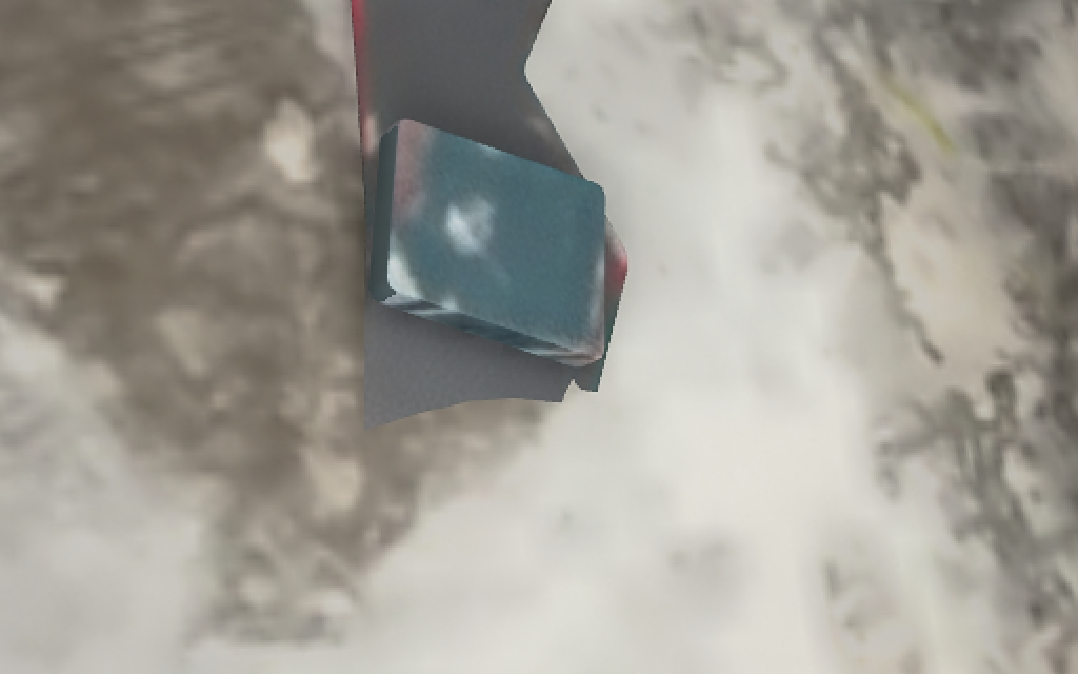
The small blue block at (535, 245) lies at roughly 0.349 m from the camera.
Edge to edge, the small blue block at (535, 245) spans 0.041 m.
